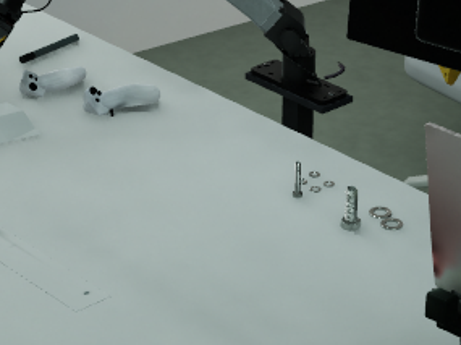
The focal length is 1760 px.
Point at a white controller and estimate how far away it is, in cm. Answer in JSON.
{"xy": [96, 106], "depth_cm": 317.6}
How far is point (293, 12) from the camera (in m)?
3.253
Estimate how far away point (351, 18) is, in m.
2.184
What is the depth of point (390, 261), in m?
2.712
